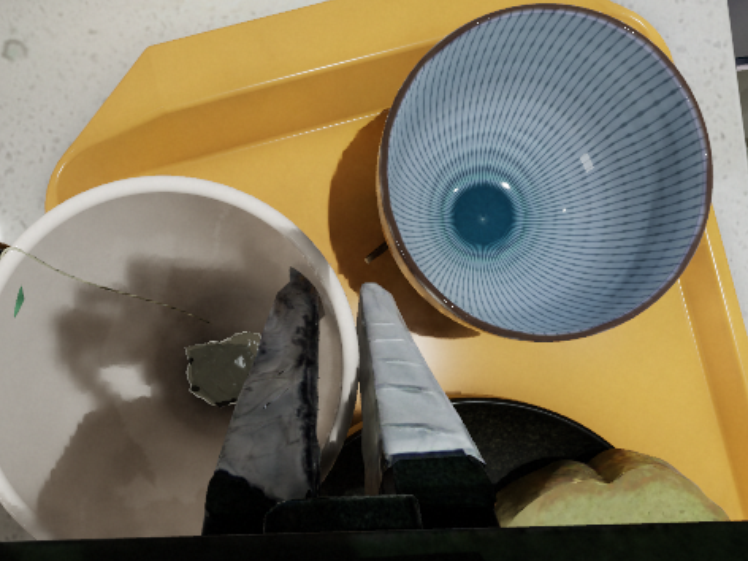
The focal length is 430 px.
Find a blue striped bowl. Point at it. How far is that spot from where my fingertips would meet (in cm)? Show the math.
Where the fingertips would meet: pixel (326, 295), depth ≈ 12.3 cm
Blue striped bowl: pixel (577, 208), depth ≈ 19.2 cm
Ahead = object depth - fingertip depth = 19.2 - 12.3 = 6.9 cm
Right of the fingertips ≈ 11.3 cm
Down from the fingertips ≈ -4.6 cm
Straight-line distance = √(ahead² + right² + down²) = √(6.9² + 11.3² + (-4.6)²) = 14.0 cm
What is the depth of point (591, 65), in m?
0.16
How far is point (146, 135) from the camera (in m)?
0.19
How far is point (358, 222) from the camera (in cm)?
21.0
